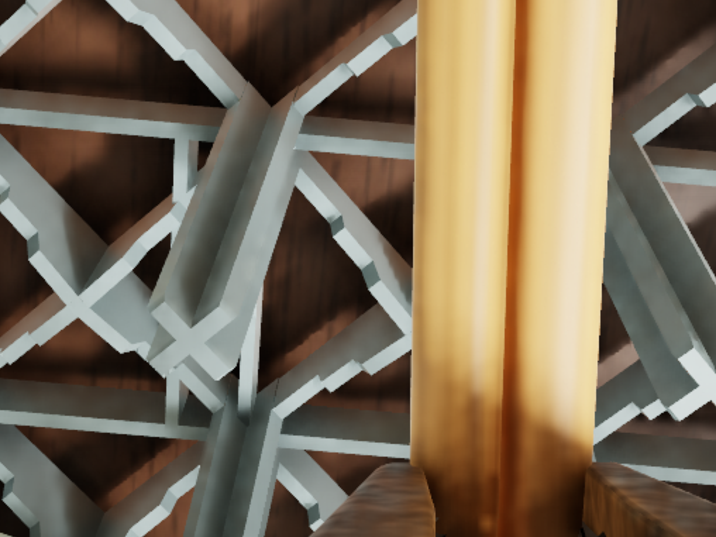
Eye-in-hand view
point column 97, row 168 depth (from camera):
23 cm.
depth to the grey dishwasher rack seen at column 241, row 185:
18 cm.
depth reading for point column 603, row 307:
24 cm.
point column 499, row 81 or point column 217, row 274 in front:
Point column 499, row 81.
